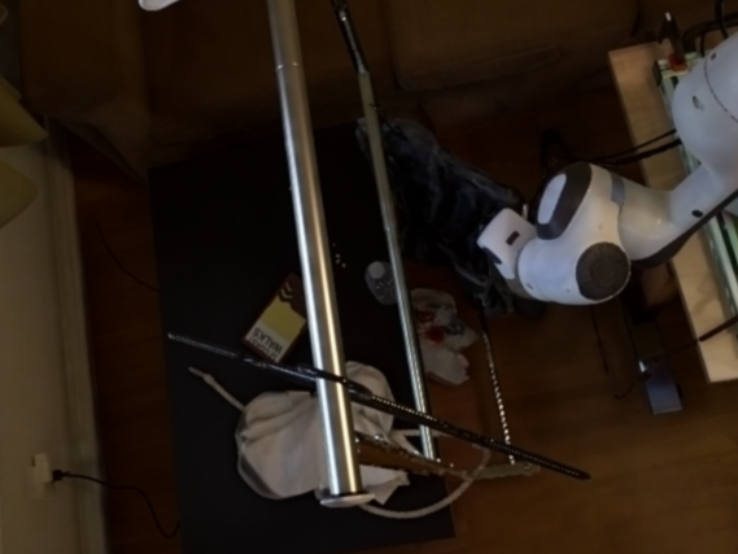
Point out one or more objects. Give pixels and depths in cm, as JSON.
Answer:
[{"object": "black coat hanger", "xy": [309, 379], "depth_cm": 74.5}]

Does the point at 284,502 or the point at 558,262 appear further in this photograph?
the point at 284,502

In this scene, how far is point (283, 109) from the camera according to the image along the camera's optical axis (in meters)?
0.699

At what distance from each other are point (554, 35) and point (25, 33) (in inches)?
46.39

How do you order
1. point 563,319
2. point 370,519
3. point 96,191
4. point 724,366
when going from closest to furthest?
1. point 724,366
2. point 370,519
3. point 563,319
4. point 96,191

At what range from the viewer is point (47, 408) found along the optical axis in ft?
6.965

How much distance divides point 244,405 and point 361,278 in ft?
1.206

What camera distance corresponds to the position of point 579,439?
2.193 m

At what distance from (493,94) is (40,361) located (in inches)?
52.64

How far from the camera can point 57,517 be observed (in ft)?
6.778

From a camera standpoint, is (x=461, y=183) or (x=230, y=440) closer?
(x=461, y=183)

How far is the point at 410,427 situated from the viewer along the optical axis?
1.805m

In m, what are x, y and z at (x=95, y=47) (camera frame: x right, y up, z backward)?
(-0.604, 0.507, -1.845)

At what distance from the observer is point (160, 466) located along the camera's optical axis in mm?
2322

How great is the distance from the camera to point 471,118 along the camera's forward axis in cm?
235.3

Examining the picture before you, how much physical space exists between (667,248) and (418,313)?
114.4 cm

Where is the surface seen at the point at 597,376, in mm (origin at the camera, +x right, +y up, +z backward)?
(552, -239, -2219)

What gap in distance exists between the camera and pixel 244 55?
206.0 centimetres
